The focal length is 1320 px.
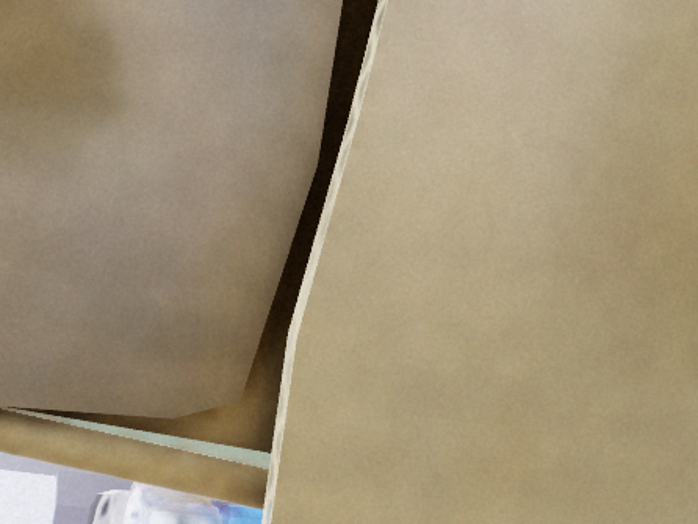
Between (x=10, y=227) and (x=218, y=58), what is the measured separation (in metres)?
0.022

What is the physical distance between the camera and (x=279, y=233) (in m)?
0.117

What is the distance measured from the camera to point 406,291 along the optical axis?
0.374ft

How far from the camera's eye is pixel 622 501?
0.121 m

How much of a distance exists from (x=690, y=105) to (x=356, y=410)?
42mm

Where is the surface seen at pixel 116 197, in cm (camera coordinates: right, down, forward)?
(-2.0, -0.5, 11.2)

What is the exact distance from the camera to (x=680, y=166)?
0.121 m

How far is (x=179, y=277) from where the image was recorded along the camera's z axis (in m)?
0.115

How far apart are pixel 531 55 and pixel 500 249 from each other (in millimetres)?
18

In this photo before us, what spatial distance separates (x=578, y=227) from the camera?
118 mm

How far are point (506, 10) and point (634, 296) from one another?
29mm

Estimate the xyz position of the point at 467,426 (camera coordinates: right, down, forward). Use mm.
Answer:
(10, 15, 116)

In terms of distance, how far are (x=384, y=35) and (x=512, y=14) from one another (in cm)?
1.2

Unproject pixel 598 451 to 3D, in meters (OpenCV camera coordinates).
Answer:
(0.023, 0.017, 0.120)

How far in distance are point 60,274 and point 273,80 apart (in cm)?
2.5

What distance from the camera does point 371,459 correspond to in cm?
11.4

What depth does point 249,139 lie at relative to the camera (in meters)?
0.115

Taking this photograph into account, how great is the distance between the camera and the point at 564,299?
118 millimetres
